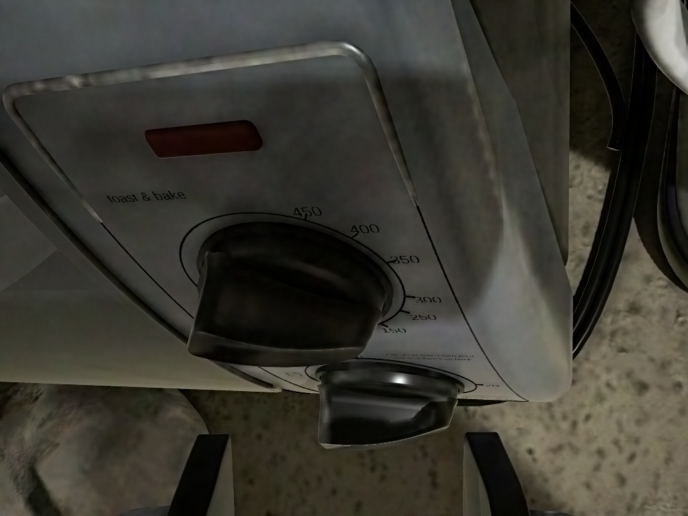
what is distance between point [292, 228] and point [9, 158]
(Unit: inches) approximately 2.0in
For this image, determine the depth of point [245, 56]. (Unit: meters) approximately 0.112m
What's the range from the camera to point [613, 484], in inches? approximately 9.9in
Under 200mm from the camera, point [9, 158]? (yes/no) yes
